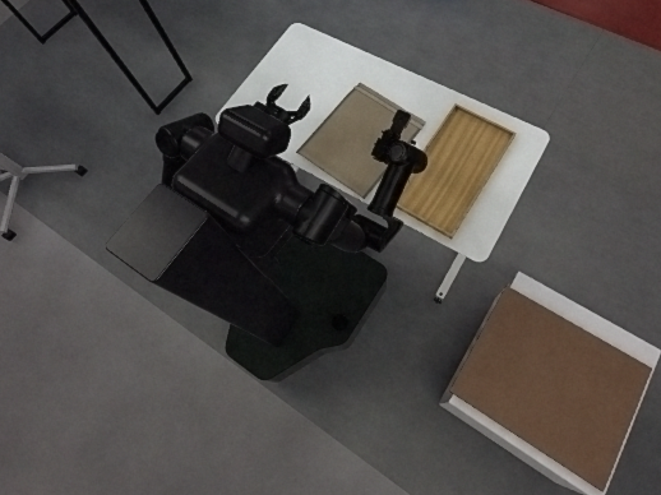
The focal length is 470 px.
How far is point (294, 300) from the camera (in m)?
2.052
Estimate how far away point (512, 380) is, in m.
1.741
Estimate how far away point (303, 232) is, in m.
1.089
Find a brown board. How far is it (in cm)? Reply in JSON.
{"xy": [523, 385], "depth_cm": 173.2}
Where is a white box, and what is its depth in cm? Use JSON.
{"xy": [549, 302], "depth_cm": 186.5}
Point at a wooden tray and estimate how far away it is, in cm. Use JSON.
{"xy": [442, 195], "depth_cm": 170.2}
